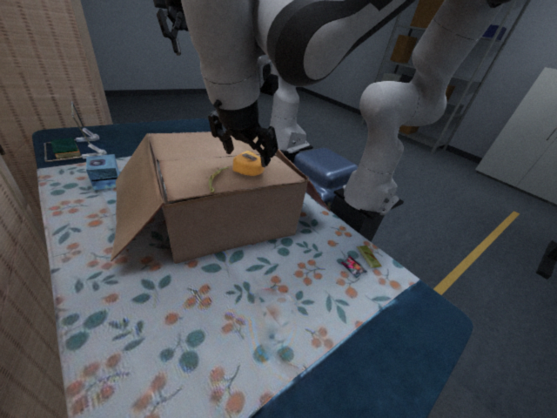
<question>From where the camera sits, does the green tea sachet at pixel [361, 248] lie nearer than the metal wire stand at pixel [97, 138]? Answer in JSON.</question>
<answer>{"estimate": true}</answer>
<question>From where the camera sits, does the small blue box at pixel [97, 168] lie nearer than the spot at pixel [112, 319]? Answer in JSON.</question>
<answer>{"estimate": false}</answer>
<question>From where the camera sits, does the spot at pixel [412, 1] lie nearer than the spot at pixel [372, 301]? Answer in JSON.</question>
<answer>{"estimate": true}</answer>
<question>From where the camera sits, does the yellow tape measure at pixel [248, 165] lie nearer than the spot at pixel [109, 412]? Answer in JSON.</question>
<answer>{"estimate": false}</answer>
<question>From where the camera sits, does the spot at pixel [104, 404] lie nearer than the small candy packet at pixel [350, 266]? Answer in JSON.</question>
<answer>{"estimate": true}</answer>
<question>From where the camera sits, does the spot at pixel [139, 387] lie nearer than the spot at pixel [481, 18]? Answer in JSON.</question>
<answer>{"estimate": true}</answer>
